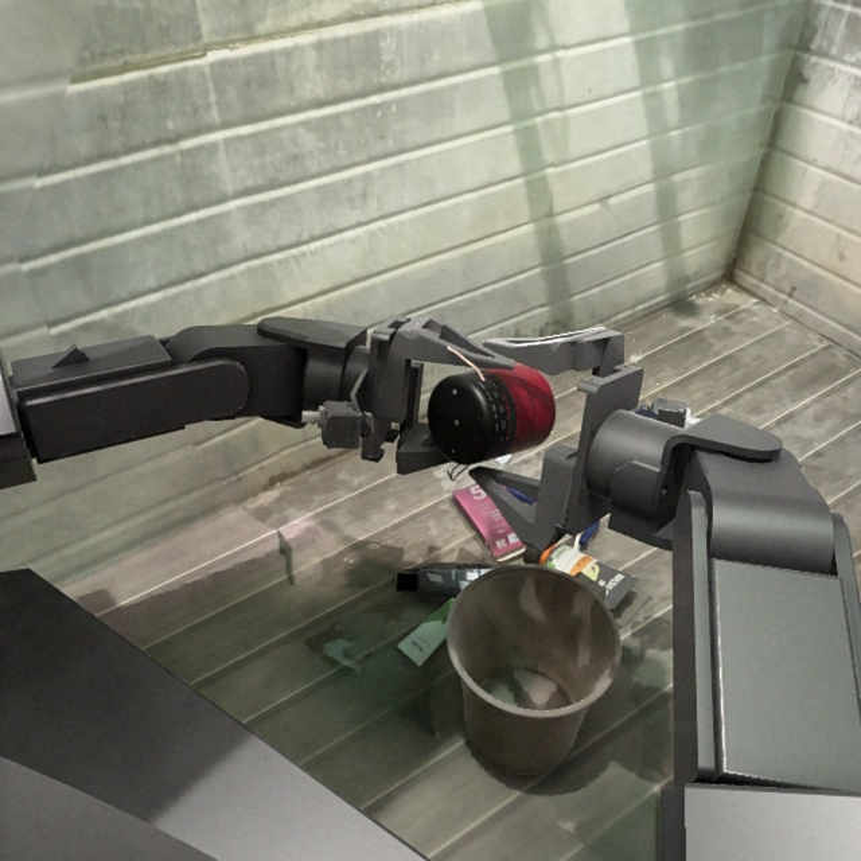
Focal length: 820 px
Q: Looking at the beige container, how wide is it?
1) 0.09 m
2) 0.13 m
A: 2)
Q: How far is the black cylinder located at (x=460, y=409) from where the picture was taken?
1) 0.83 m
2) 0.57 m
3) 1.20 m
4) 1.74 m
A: 2)
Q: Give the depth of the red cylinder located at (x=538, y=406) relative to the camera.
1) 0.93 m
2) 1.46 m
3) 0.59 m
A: 3)
